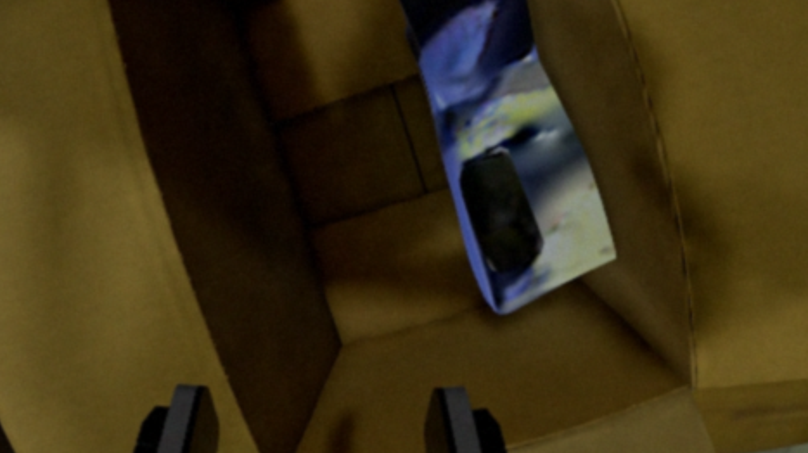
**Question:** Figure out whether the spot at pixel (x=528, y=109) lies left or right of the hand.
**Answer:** Right

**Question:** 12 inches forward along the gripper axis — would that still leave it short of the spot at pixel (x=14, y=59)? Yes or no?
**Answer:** No

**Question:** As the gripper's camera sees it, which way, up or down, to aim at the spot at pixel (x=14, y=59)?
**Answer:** Up

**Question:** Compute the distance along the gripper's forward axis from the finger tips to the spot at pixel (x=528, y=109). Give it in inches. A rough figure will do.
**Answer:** 9 inches

